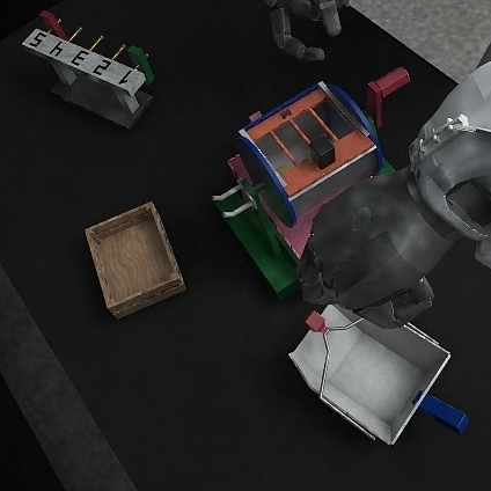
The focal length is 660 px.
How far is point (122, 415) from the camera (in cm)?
71.7
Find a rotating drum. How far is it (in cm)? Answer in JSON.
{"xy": [246, 232], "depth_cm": 76.7}
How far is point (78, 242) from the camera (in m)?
0.84
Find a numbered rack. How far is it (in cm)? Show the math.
Pixel: (115, 96)
Edge pixels: (25, 40), (153, 100)
Size in the image = sqrt((153 - 25)**2 + (100 - 40)**2) = 141 px
Real size ~ 19.4 cm
Distance from the camera = focal length * real size / size in the image = 660 * 19.4 / 141 = 90.8 cm
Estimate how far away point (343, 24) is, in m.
0.93
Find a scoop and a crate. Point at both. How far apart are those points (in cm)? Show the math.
Scoop: at (360, 371), depth ~ 68.8 cm
Crate: at (131, 265), depth ~ 79.8 cm
Offset in the image plane ~ 27.4 cm
Depth offset = 79.8 - 68.8 = 11.0 cm
Total distance = sqrt(offset in the image plane**2 + depth offset**2) = sqrt(27.4**2 + 11.0**2) = 29.5 cm
